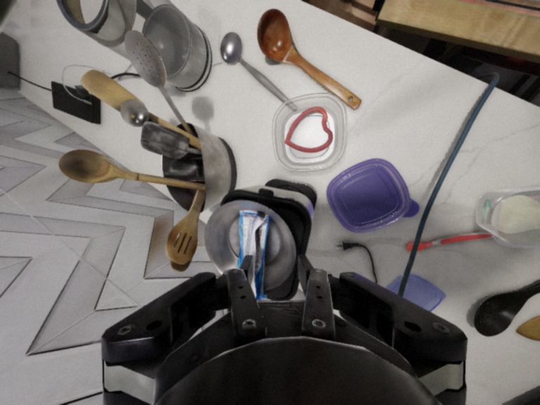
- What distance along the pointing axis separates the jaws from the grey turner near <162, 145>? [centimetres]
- Approximately 21.9 cm.
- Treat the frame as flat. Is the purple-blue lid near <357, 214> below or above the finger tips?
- In the frame, the purple-blue lid near <357, 214> is above the finger tips.
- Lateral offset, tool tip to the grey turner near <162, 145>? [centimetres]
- Probably 24.3 cm left.
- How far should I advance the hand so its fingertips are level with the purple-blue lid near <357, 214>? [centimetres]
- 27.9 cm from the fingertips.
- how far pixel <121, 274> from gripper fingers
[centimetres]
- Distance is 35.1 cm.
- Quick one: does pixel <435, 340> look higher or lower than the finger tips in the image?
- Pixel <435, 340> is lower in the image.
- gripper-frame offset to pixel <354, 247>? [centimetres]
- It's 22.6 cm right, 7.3 cm down and 30.0 cm forward.
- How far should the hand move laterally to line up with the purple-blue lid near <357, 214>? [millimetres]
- Best guess: 221 mm right.
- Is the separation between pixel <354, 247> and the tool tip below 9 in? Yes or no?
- no
